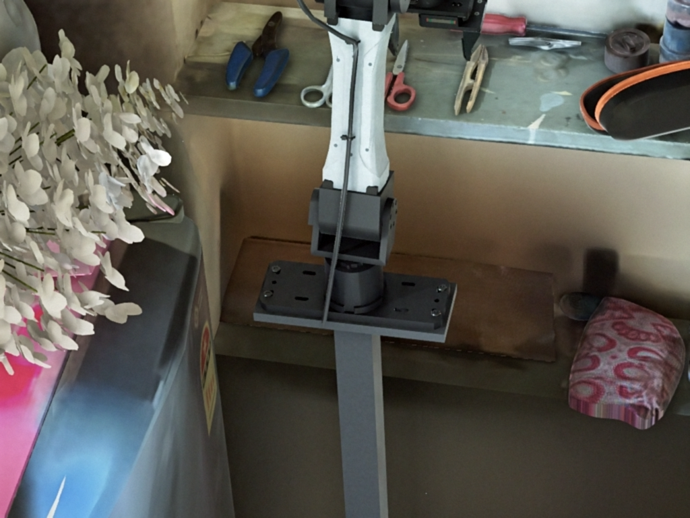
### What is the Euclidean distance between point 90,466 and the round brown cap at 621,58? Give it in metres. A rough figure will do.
0.8

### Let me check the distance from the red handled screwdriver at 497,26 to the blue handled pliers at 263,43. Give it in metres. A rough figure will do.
0.3

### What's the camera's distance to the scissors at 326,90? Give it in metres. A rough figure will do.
3.0

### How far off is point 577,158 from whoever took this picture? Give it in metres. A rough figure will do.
3.2

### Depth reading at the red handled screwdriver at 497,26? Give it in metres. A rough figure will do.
3.1

